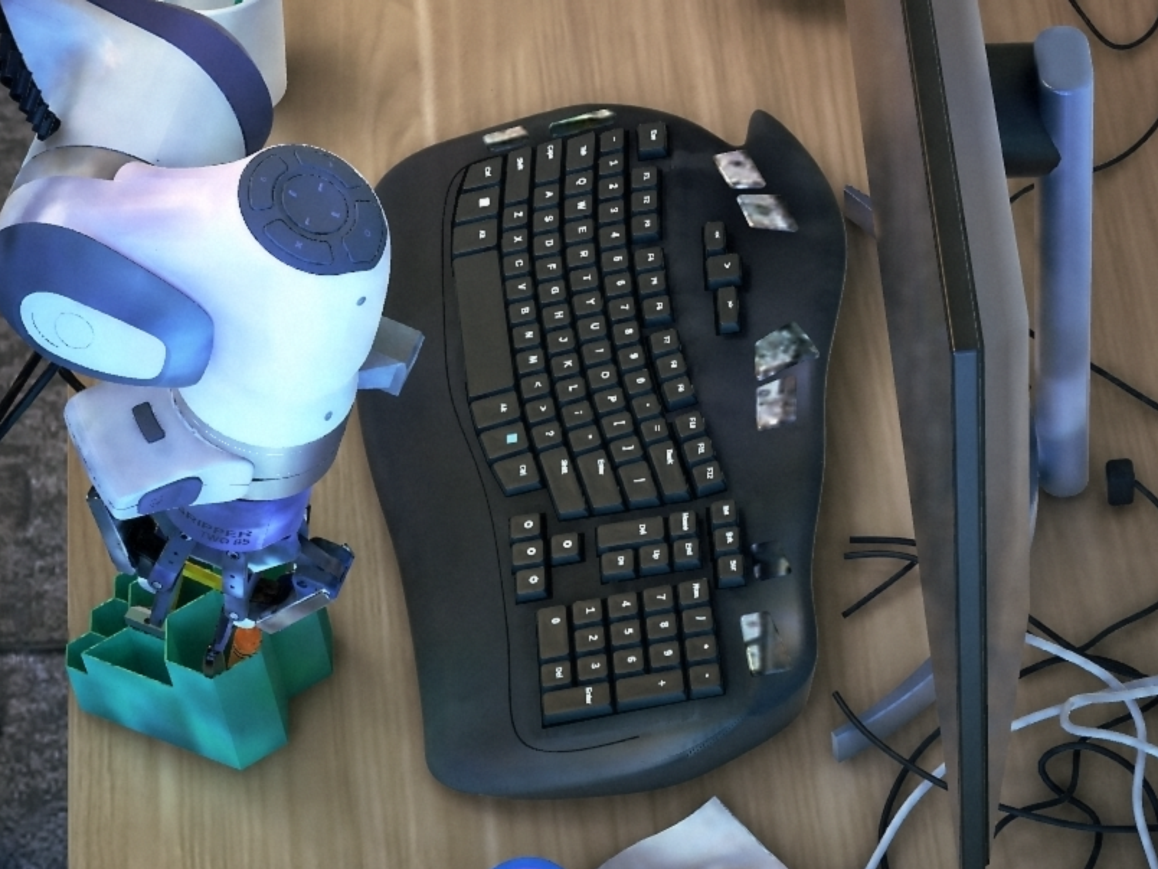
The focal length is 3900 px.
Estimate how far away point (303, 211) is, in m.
1.728
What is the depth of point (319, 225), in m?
1.728
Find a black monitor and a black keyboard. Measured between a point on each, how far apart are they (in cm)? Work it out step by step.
Black monitor: pixel (925, 156), depth ≈ 169.2 cm
Black keyboard: pixel (656, 603), depth ≈ 213.2 cm
Offset in the image plane ≈ 24.2 cm
Depth offset = 213.2 - 169.2 = 44.0 cm
Total distance = √(offset in the image plane² + depth offset²) = √(24.2² + 44.0²) = 50.2 cm
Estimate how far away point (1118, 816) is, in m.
2.080
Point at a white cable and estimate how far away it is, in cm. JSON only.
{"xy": [1131, 689], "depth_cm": 208.9}
